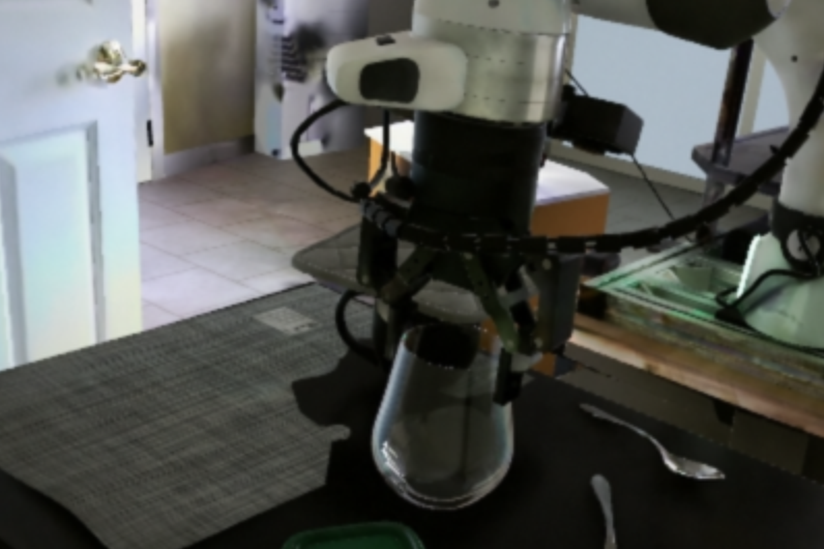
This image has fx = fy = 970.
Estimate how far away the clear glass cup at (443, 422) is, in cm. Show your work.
Physical span ~ 11.9 cm
Edge pixels: (443, 323), (443, 509)
Apparent span = 509 - 323 = 186 px
Distance from the camera = focal length * physical span / apparent span = 970 * 11.9 / 186 = 62.1 cm
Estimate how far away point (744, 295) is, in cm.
108.4
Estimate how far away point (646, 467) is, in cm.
83.3
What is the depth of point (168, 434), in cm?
80.4
